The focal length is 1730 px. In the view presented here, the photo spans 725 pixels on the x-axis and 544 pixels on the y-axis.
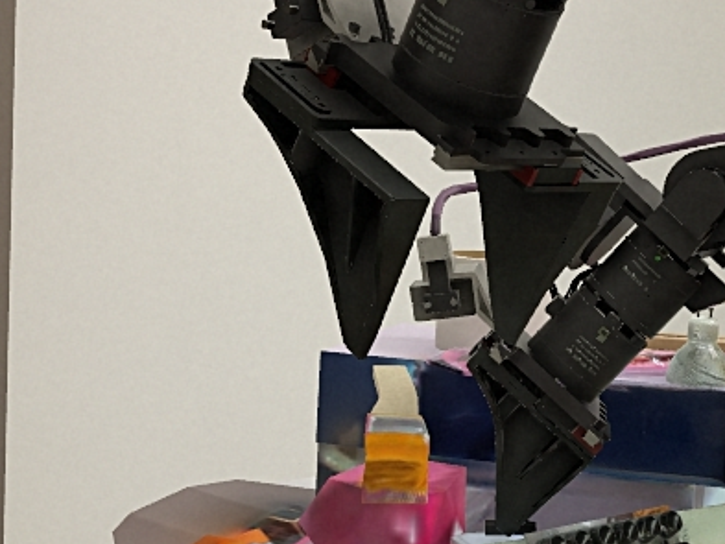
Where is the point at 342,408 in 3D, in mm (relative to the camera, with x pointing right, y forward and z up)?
(-15, 1250, -99)

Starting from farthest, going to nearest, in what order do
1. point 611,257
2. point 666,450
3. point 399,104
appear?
point 666,450 > point 611,257 > point 399,104

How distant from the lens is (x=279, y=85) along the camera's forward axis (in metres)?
0.69

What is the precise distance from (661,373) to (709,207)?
0.745 feet

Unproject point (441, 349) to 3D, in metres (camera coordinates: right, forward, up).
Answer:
(0.059, 1.287, -0.058)

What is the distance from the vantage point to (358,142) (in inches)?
27.07

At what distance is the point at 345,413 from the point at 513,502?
7.36 inches

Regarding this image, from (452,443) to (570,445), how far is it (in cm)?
16.4

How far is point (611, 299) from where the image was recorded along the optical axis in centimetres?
106.6

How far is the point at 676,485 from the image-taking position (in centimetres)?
118.2

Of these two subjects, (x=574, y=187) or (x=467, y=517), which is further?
(x=467, y=517)

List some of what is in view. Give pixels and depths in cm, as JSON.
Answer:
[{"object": "orange paint brush", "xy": [403, 469], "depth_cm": 109.5}]

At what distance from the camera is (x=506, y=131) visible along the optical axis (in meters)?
0.69

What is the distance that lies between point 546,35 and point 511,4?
0.03 m

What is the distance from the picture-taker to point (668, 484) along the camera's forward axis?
1184 millimetres

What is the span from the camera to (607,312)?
3.533ft

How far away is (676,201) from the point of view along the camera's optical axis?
102.8cm

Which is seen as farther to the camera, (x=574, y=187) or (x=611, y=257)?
(x=611, y=257)
